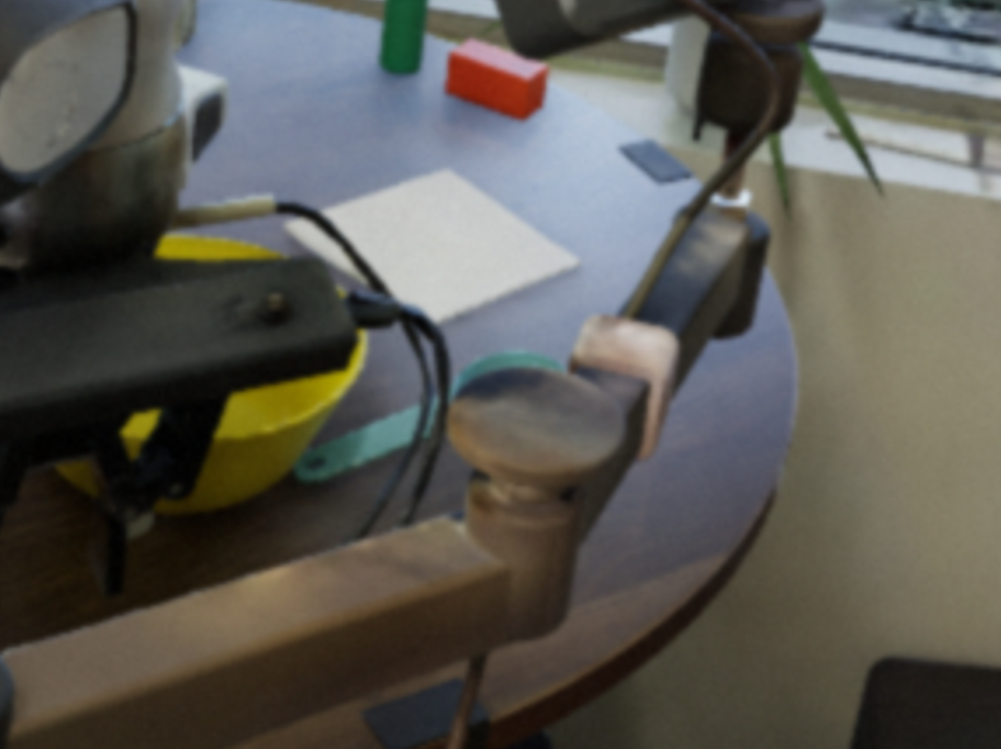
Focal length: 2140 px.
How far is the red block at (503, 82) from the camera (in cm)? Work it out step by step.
Actual size ≈ 6.7 cm
Opposite edges: (448, 62), (545, 97)
Size in pixels = √((545 − 448)² + (97 − 62)²) = 103 px
Distance from the camera = focal length × actual size ÷ size in pixels = 2140 × 6.7 ÷ 103 = 139.2 cm
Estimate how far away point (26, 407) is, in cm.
67.4
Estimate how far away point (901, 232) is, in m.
1.849
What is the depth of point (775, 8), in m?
0.654
